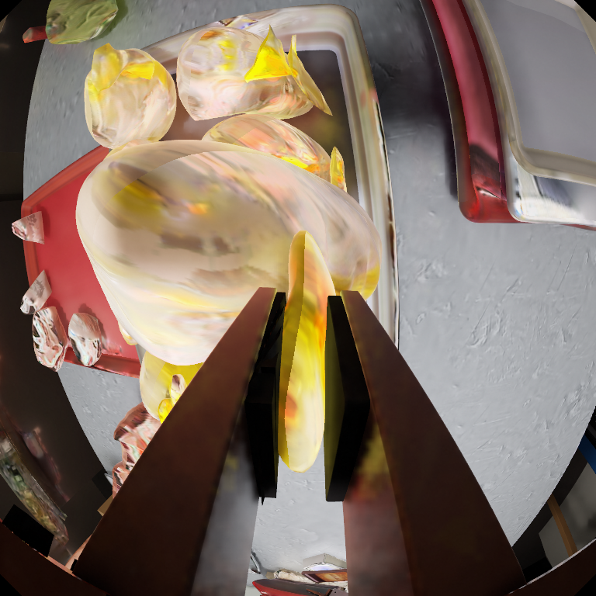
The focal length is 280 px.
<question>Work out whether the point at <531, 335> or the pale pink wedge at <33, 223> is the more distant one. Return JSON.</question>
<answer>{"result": "pale pink wedge at <33, 223>"}</answer>
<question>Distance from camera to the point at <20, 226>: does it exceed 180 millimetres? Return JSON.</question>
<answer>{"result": true}</answer>
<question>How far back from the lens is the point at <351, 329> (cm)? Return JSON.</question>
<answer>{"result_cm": 4.7}</answer>
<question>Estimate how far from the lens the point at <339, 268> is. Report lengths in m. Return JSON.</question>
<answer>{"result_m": 0.091}</answer>
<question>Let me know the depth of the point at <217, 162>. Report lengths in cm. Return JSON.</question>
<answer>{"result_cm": 7.5}</answer>
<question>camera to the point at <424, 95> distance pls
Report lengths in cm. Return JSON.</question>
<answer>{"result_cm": 25.0}</answer>
